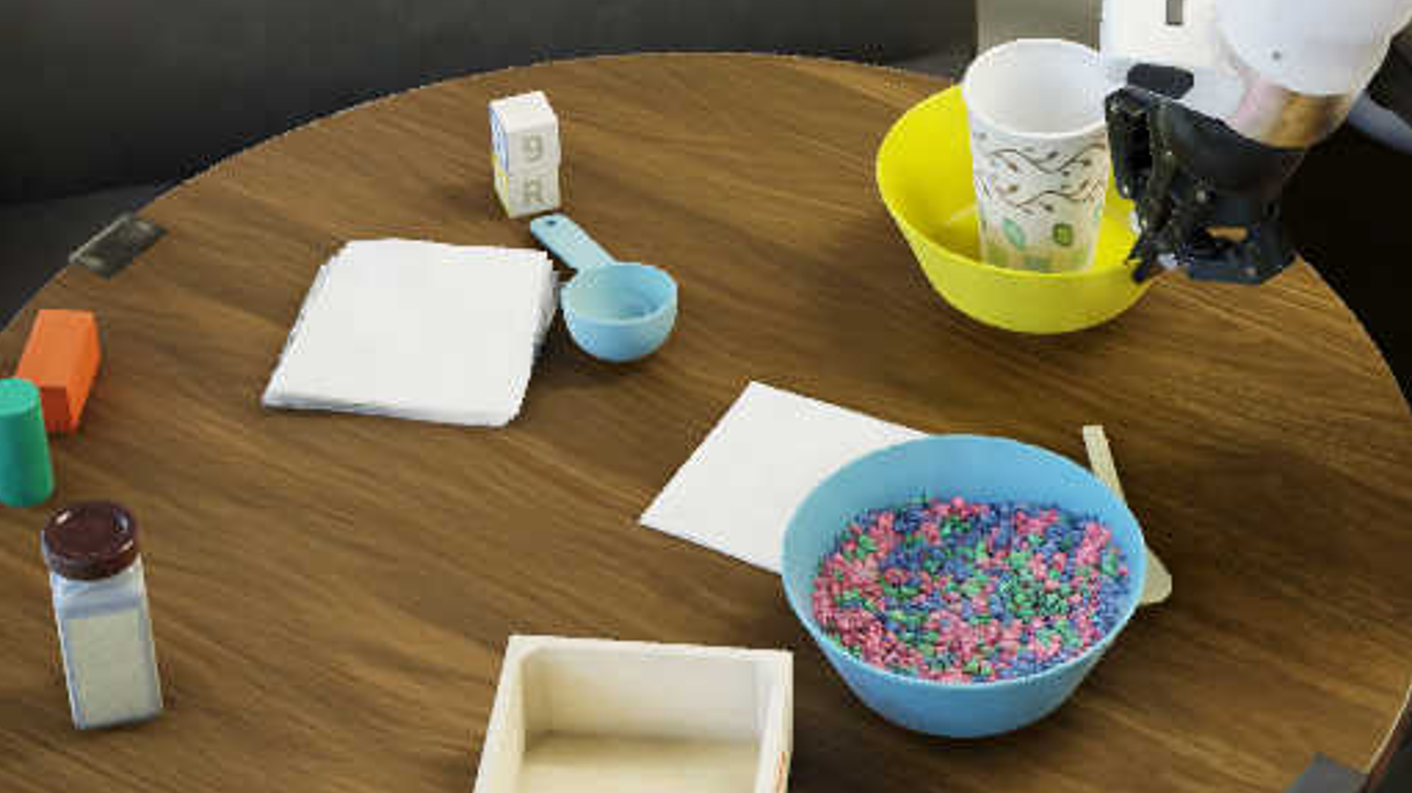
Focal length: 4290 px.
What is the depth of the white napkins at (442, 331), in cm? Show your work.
True size ~ 12.9 cm
Opposite edges: (298, 318), (544, 341)
Size in pixels = sqrt((544 - 298)**2 + (341 - 318)**2) = 247 px
Distance = focal length * true size / size in pixels = 4290 * 12.9 / 247 = 224.1 cm
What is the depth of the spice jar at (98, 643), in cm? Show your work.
True size ~ 4.2 cm
Opposite edges: (61, 650), (151, 635)
Size in pixels = sqrt((151 - 61)**2 + (650 - 635)**2) = 91 px
Distance = focal length * true size / size in pixels = 4290 * 4.2 / 91 = 198.0 cm
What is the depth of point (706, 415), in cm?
222.7
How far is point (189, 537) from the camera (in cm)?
214.8
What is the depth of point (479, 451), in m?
2.202
